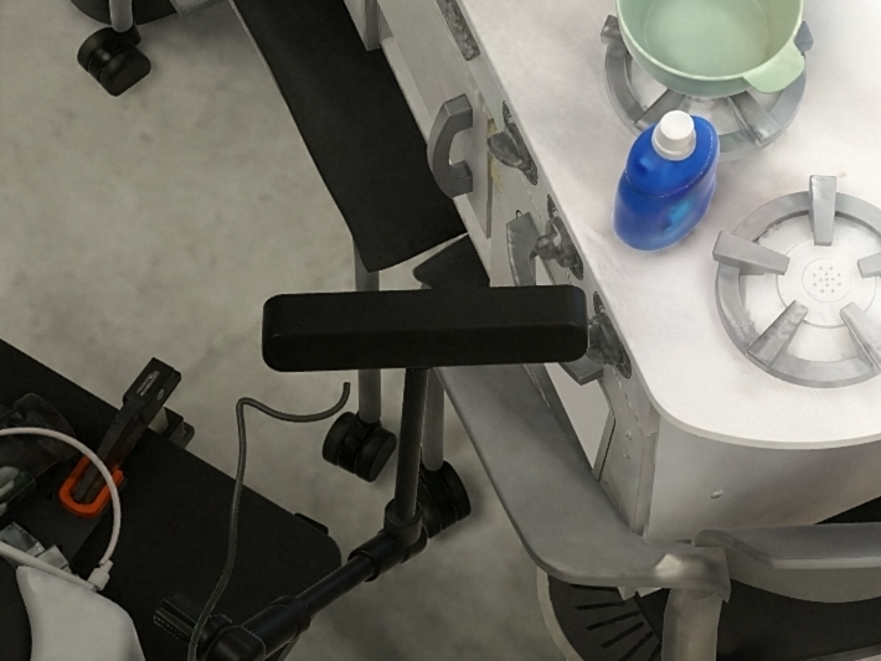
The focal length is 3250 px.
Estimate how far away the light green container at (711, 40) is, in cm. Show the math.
True size ≈ 11.9 cm
Opposite edges: (615, 2), (803, 2)
Apparent size = 803 - 615 = 188 px
Distance = focal length · true size / apparent size = 3250 · 11.9 / 188 = 205.7 cm
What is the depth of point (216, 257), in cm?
297.8
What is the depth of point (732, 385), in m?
2.001
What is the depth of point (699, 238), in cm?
205.0
